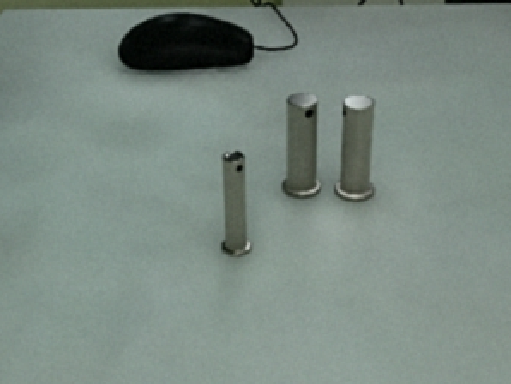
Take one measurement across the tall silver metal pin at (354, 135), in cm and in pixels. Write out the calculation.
True span ≈ 6.7 cm
Endpoints: (354, 96), (354, 201)
Apparent span = 201 - 96 = 105 px
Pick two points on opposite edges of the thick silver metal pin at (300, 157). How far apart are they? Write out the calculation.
True span ≈ 6.7 cm
Endpoints: (300, 92), (300, 198)
Apparent span = 198 - 92 = 106 px
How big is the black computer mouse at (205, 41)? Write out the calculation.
True span ≈ 10.9 cm
Endpoints: (120, 41), (253, 41)
Apparent span = 253 - 120 = 133 px
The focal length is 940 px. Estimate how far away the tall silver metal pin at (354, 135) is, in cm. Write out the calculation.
Distance from the camera = focal length · true span / apparent span = 940 · 6.7 / 105 = 60.0 cm
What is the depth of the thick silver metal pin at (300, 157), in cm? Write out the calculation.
Distance from the camera = focal length · true span / apparent span = 940 · 6.7 / 106 = 59.4 cm
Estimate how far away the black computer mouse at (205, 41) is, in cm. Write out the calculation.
Distance from the camera = focal length · true span / apparent span = 940 · 10.9 / 133 = 77.0 cm
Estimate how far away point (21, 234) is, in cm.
57.5
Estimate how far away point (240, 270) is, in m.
0.534
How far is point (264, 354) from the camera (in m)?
0.475
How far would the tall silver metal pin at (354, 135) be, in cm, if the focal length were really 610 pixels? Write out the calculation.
Distance from the camera = focal length · true span / apparent span = 610 · 6.7 / 105 = 38.9 cm
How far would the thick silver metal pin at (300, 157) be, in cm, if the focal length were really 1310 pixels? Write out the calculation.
Distance from the camera = focal length · true span / apparent span = 1310 · 6.7 / 106 = 82.8 cm
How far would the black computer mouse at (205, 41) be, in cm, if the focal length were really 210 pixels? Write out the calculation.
Distance from the camera = focal length · true span / apparent span = 210 · 10.9 / 133 = 17.2 cm
